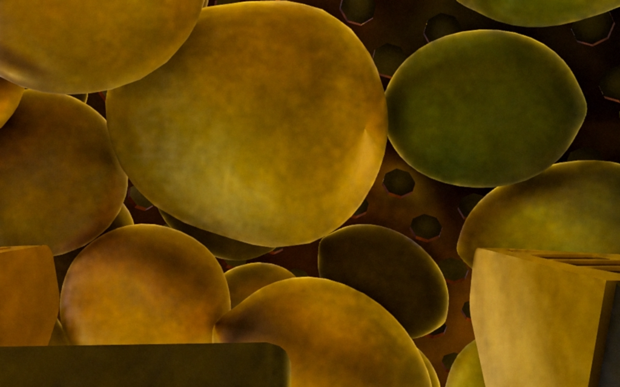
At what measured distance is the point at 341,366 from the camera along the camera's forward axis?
0.17m

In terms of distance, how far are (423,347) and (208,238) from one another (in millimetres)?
98

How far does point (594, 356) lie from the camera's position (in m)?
0.07

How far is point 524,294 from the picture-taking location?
0.325ft

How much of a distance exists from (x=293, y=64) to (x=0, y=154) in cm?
7.9

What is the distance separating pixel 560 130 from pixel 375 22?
68 millimetres

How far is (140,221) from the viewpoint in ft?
0.87

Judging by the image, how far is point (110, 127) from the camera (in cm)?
17.5

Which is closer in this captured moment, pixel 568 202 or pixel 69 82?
pixel 69 82

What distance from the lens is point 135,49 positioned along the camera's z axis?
12.5 centimetres

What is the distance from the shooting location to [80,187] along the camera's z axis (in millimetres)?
176

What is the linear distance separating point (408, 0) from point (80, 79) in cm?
11.0

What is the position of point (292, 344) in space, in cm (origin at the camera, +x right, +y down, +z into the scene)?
(-0.4, 3.9, 17.1)

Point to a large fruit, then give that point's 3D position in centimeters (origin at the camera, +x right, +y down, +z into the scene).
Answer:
(315, 120), at (0.1, -1.7, 15.1)

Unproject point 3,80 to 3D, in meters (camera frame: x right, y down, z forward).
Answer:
(-0.068, -0.025, 0.147)

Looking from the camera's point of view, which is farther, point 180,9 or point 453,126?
point 453,126

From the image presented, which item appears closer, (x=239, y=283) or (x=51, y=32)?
(x=51, y=32)

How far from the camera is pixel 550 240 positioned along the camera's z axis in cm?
18.3
